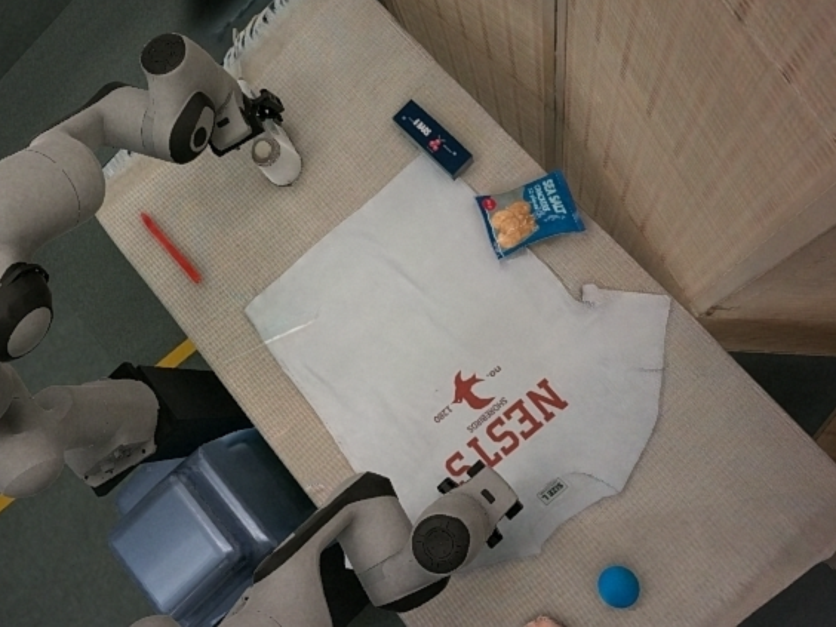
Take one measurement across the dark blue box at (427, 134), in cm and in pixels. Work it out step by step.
Physical span ≈ 16.5 cm
Endpoints: (401, 109), (465, 169)
Apparent span = √((465 − 401)² + (169 − 109)²) = 88 px
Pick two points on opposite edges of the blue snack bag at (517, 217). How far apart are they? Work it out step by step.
Physical span ≈ 15.8 cm
Endpoints: (485, 228), (573, 199)
Apparent span = √((573 − 485)² + (228 − 199)²) = 93 px
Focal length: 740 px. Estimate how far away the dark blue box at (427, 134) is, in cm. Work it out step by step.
Depth = focal length × physical span ÷ apparent span = 740 × 16.5 ÷ 88 = 138.8 cm
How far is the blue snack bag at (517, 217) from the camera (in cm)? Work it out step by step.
Depth = focal length × physical span ÷ apparent span = 740 × 15.8 ÷ 93 = 125.7 cm
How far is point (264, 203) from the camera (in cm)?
144.2
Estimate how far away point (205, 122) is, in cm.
110.3
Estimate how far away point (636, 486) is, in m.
1.216
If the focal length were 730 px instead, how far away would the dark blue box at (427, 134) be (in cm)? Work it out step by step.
Depth = focal length × physical span ÷ apparent span = 730 × 16.5 ÷ 88 = 136.9 cm
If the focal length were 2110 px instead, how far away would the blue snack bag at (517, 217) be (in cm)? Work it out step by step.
Depth = focal length × physical span ÷ apparent span = 2110 × 15.8 ÷ 93 = 358.5 cm
